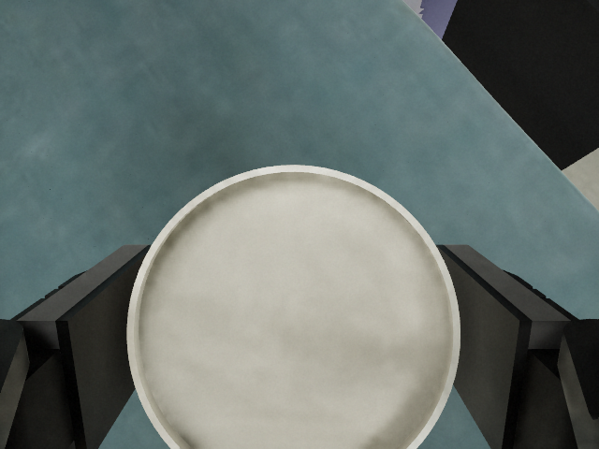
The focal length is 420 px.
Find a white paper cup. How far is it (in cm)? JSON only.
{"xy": [345, 326], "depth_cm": 6.9}
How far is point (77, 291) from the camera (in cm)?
6.3
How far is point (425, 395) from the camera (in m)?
0.068
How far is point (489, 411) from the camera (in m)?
0.062
